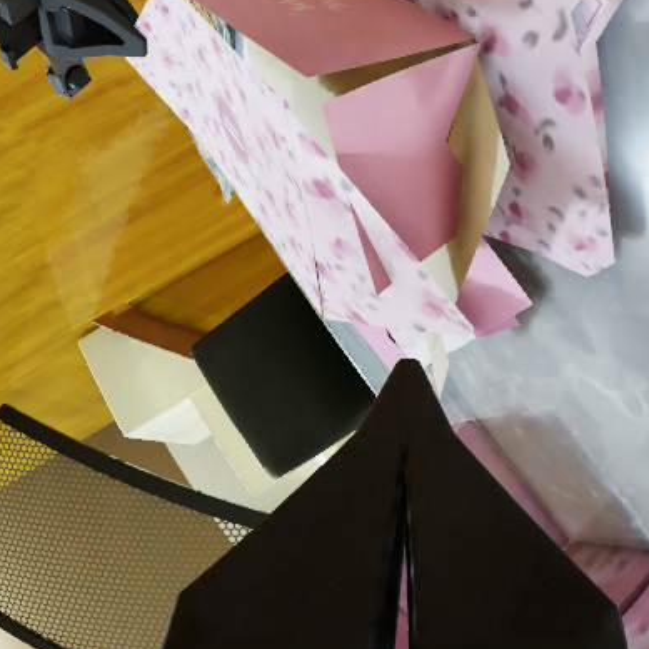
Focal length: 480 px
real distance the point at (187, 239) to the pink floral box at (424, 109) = 107 cm
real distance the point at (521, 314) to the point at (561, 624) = 22 cm
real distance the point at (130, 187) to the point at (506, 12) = 87 cm
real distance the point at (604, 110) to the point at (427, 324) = 9 cm
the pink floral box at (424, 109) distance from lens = 13 cm
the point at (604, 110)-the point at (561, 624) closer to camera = the point at (561, 624)
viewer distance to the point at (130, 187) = 85 cm
